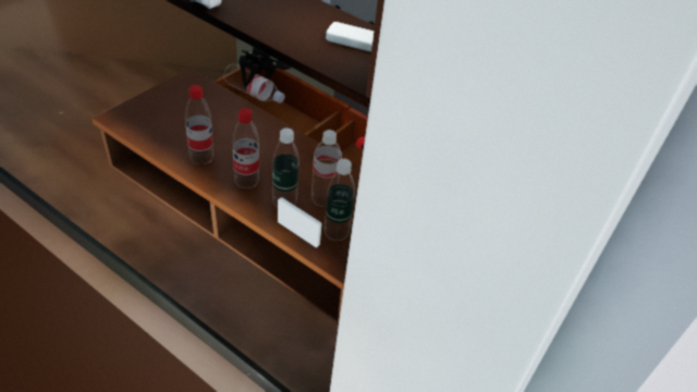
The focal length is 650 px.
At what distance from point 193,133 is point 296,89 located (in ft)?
1.785

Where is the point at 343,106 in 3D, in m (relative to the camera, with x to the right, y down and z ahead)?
(-0.015, -0.274, 1.970)

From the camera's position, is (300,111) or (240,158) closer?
(240,158)

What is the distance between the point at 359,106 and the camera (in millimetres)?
2060

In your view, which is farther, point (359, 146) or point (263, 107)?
point (263, 107)

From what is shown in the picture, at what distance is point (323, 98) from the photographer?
200.7cm

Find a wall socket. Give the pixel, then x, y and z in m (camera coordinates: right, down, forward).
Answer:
(307, 232), at (-0.090, 0.080, 1.423)

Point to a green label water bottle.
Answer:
[340, 182]

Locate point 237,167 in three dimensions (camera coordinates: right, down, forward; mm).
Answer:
(-271, -71, 1585)

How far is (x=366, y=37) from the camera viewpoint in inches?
47.14

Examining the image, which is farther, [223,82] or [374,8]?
[223,82]

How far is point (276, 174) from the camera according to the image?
4.978 feet

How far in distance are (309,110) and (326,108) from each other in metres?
0.080

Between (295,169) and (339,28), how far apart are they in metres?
0.404

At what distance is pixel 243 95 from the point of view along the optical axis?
2151 mm

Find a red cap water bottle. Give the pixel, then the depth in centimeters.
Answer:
(198, 132), 160.1 centimeters

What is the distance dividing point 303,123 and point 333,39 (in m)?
0.877

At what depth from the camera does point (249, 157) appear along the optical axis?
155.9 centimetres

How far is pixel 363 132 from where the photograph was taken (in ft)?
6.473

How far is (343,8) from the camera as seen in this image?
1808 millimetres
